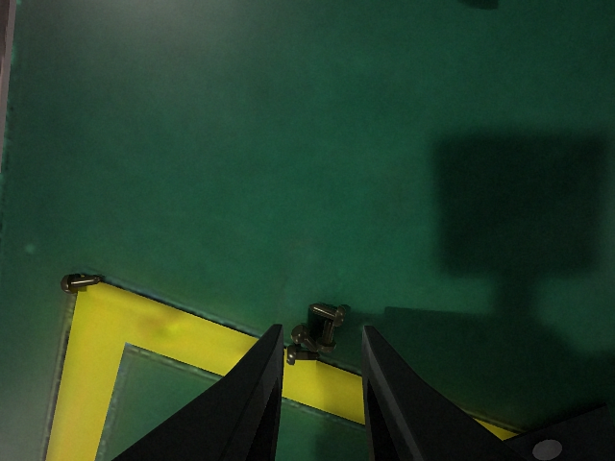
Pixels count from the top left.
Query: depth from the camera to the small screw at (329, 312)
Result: 12.7 cm.
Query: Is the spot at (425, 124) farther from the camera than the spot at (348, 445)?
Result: No.
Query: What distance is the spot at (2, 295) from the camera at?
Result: 13.5 cm.
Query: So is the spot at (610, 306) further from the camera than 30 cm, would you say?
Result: No.
